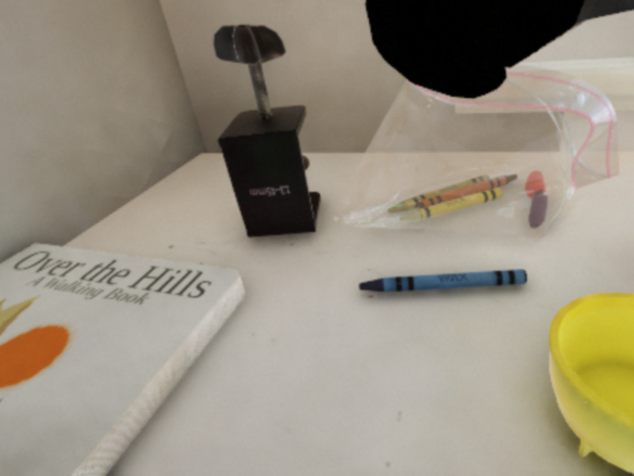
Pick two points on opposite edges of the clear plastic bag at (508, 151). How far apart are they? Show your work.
Physical size ≈ 14.1 cm
Edges: (372, 139), (619, 161)
Size in pixels = sqrt((619 - 372)^2 + (161 - 139)^2) = 248 px
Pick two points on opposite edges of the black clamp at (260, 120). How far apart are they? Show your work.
Physical size ≈ 12.5 cm
Edges: (244, 24), (280, 234)
Size in pixels = sqrt((280 - 244)^2 + (234 - 24)^2) = 213 px
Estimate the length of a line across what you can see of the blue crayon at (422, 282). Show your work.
Physical size ≈ 8.5 cm
Edges: (358, 286), (526, 276)
Size in pixels = sqrt((526 - 358)^2 + (286 - 276)^2) = 168 px
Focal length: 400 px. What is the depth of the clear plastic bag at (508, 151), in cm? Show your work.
Distance = focal length * physical size / size in pixels = 400 * 14.1 / 248 = 22.7 cm
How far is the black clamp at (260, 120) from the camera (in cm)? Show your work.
Distance = focal length * physical size / size in pixels = 400 * 12.5 / 213 = 23.5 cm
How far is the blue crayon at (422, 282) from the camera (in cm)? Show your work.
Distance = focal length * physical size / size in pixels = 400 * 8.5 / 168 = 20.2 cm
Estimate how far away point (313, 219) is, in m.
0.266
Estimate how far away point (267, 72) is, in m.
0.381
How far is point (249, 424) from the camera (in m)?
0.156
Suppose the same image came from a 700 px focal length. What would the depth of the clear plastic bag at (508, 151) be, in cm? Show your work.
Distance = focal length * physical size / size in pixels = 700 * 14.1 / 248 = 39.8 cm
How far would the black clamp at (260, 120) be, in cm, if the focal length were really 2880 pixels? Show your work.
Distance = focal length * physical size / size in pixels = 2880 * 12.5 / 213 = 169.0 cm
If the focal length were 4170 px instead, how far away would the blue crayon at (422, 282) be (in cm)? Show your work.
Distance = focal length * physical size / size in pixels = 4170 * 8.5 / 168 = 211.0 cm
